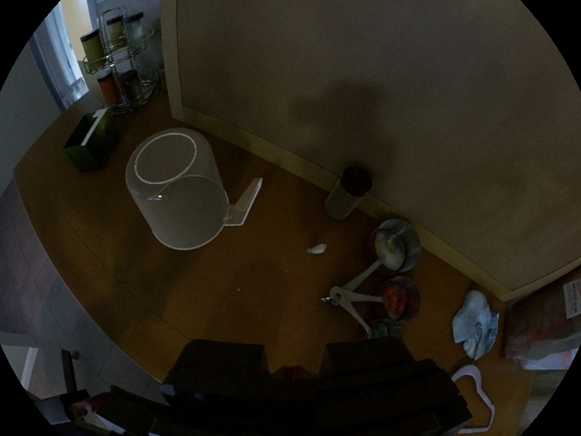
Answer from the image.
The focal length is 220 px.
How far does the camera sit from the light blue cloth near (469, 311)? Roughly 0.293 m.
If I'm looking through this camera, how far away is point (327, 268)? I'd say 0.308 m.
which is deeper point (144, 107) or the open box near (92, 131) The more distant is point (144, 107).
